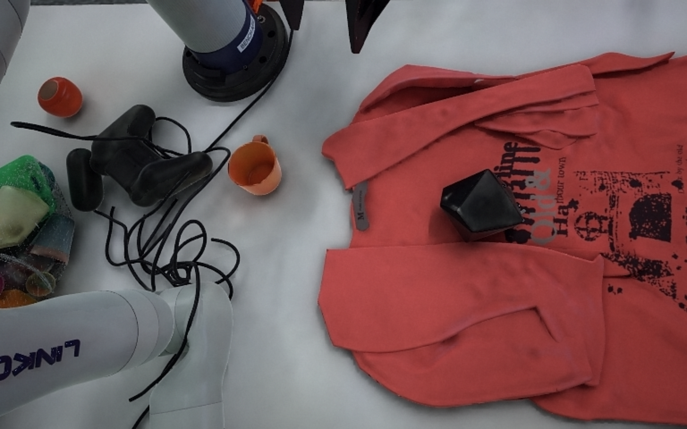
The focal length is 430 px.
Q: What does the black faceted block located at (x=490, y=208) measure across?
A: 0.066 m
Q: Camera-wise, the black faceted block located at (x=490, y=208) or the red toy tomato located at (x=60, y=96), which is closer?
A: the black faceted block
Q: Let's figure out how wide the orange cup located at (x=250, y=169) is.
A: 0.057 m
